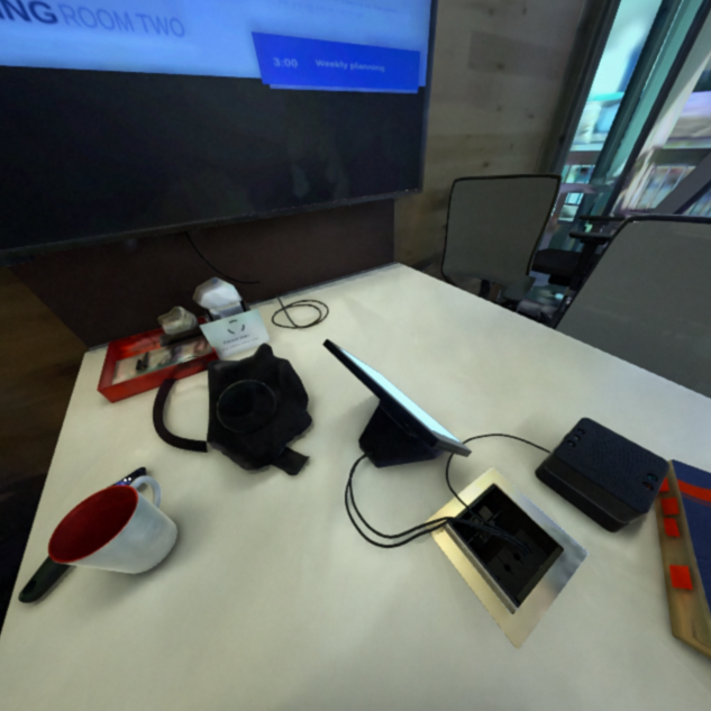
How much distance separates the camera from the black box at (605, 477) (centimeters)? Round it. 31 centimetres
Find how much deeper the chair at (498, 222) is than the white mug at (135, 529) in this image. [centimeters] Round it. 93 centimetres
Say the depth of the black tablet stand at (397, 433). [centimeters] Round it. 44 centimetres
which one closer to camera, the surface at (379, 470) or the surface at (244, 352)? The surface at (379, 470)
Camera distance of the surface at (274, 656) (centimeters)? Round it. 27 centimetres
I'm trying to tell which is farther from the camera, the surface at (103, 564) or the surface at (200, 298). The surface at (200, 298)
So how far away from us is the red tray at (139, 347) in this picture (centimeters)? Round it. 84 centimetres
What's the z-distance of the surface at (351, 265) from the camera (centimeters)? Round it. 116 centimetres
